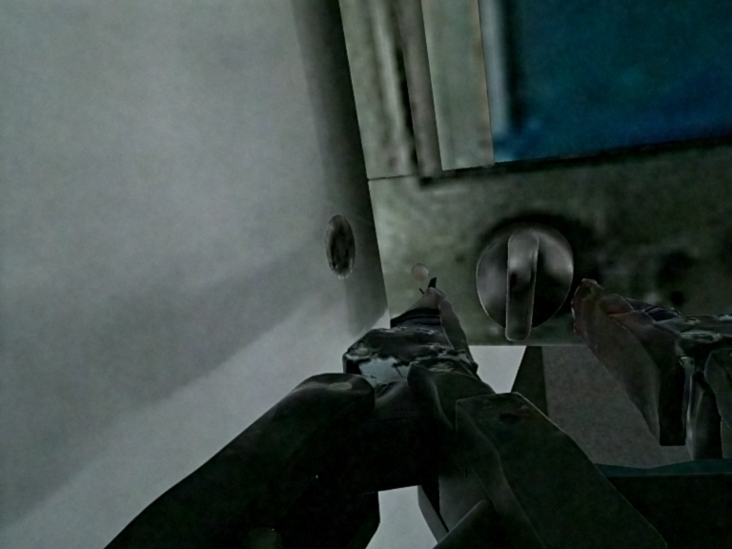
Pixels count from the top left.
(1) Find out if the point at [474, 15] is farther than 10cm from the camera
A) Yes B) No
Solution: A)
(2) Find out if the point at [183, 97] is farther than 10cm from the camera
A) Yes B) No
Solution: A)
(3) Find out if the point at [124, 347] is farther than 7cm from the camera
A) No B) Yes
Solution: B)
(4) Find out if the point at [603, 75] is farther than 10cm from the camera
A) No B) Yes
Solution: B)
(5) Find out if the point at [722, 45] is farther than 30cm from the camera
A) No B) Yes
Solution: A)
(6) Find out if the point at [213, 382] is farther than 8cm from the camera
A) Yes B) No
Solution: A)
